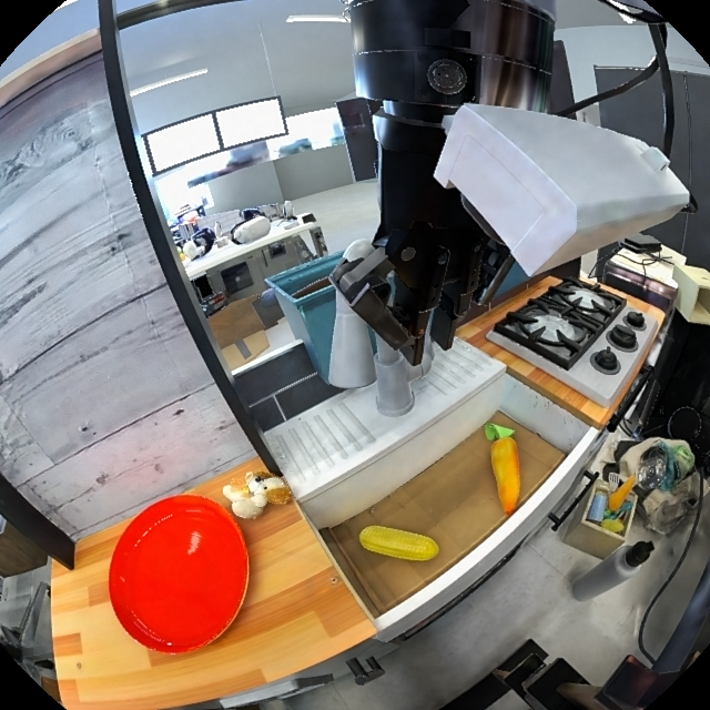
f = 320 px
Check whether the distance from the camera to the yellow corn at pixel column 429, row 549 is below 8 inches. Yes or no? Answer: no
The red plate at pixel column 163, row 595 nearer to the lens than the orange carrot at pixel column 505, row 464? Yes or no? Answer: yes
Is it more than 20 inches from the camera to the small plush dog at pixel column 250, row 505? Yes or no? Answer: no
Of the two, the point at column 382, row 260 and the stove knob at pixel column 629, row 341, which one is farther back? Answer: the stove knob at pixel column 629, row 341
I'd like the distance from the camera to the point at column 689, row 295. Answer: roughly 18.8 inches
For this image, determine the depth of the point at column 186, row 581. Answer: roughly 8.8 inches
Please compare the point at column 312, row 368 and the point at column 344, row 324 and say which is nearer to the camera. Answer: the point at column 344, row 324
